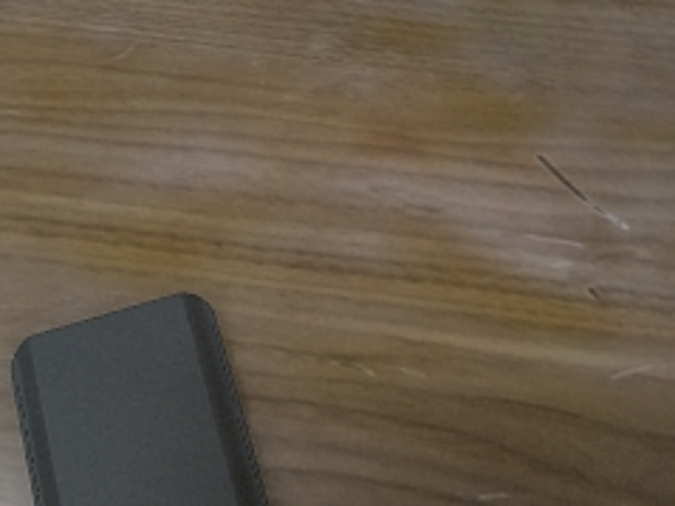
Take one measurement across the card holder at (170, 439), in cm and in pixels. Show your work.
Actual size ≈ 6.4 cm
Opposite edges: (31, 482), (251, 442)
Size in the image = √((251 − 31)² + (482 − 442)²) = 224 px
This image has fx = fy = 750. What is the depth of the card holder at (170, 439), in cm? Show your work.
Depth = focal length × actual size / size in the image = 750 × 6.4 / 224 = 21.4 cm
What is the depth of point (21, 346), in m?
0.229
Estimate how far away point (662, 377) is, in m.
0.234
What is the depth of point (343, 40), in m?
0.276
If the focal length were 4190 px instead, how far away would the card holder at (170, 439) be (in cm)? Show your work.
Depth = focal length × actual size / size in the image = 4190 × 6.4 / 224 = 119.7 cm
